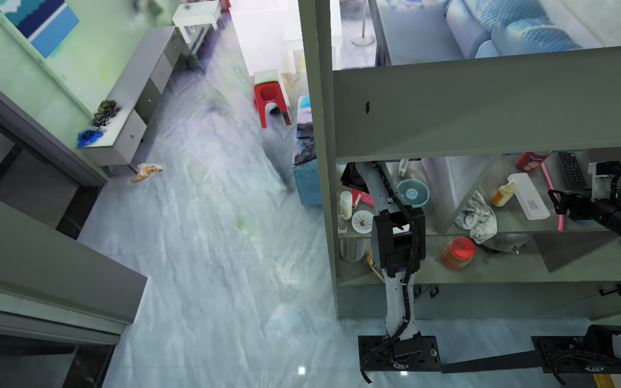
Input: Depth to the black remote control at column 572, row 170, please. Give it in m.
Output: approximately 0.89 meters
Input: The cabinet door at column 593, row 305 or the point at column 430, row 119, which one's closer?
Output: the point at column 430, row 119
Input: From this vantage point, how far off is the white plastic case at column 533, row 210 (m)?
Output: approximately 0.82 meters
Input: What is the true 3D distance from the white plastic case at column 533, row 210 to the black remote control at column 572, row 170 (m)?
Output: approximately 0.23 meters
